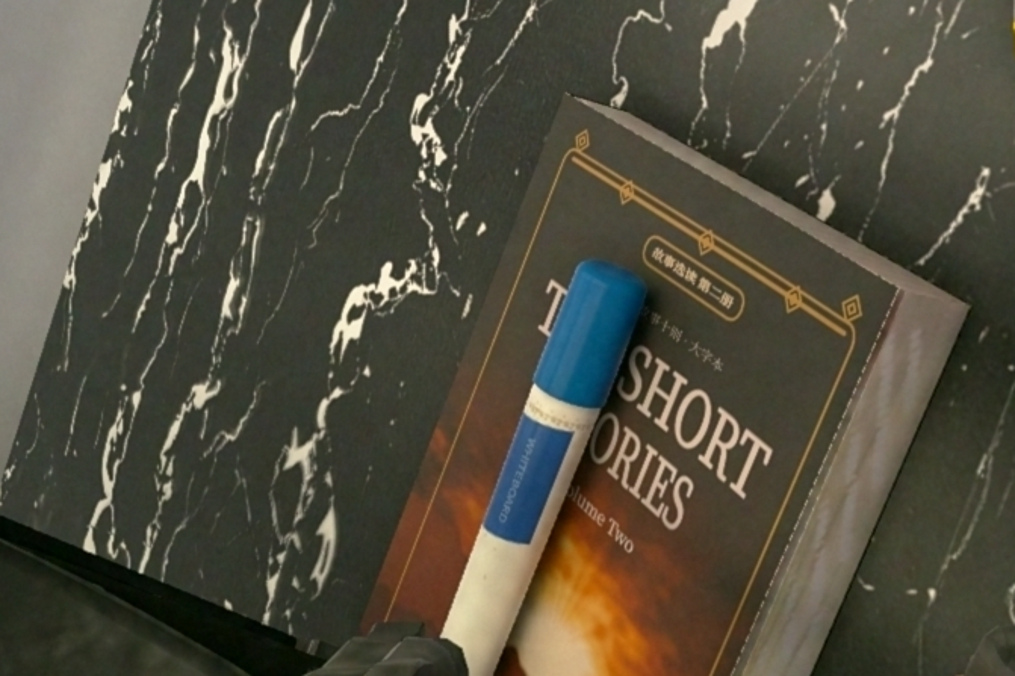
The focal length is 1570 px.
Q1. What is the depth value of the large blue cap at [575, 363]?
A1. The depth is 371 millimeters.

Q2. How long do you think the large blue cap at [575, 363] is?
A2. It comes to about 34 millimeters.

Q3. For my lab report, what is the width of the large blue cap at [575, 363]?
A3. About 18 millimeters across.

